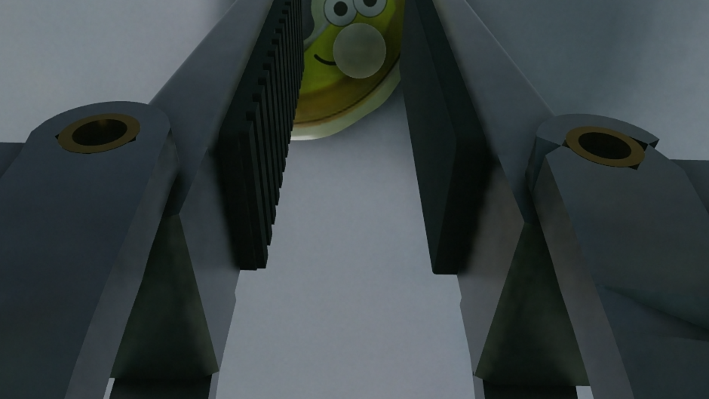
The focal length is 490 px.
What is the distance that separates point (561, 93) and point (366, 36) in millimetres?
56

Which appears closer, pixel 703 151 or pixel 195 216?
pixel 195 216

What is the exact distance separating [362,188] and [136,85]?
0.218ft

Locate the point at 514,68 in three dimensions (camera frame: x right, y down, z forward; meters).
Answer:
(0.020, -0.017, 0.062)

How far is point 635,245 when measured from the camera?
0.100 feet

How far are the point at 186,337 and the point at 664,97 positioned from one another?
0.448ft

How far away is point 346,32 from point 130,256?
0.310ft

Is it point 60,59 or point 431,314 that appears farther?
point 431,314

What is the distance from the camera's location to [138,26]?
126mm

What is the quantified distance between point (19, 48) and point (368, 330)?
0.124 m

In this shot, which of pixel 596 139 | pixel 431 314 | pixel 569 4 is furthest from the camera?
pixel 431 314

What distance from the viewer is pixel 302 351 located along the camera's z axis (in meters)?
0.155

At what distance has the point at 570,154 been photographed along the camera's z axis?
3.8cm

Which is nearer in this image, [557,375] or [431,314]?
[557,375]

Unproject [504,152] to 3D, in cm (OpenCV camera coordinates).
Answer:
(1.4, -0.4, 4.7)

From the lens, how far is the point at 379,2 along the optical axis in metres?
0.121

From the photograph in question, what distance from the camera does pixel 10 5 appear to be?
125mm

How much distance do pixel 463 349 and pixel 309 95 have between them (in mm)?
92

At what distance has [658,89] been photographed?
131mm

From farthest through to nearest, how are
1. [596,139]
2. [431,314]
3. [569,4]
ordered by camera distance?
[431,314], [569,4], [596,139]

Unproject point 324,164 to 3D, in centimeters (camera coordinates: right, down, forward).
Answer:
(-0.8, -1.0, 13.7)

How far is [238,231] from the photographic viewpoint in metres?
0.057

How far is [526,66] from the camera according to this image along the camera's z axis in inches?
5.09
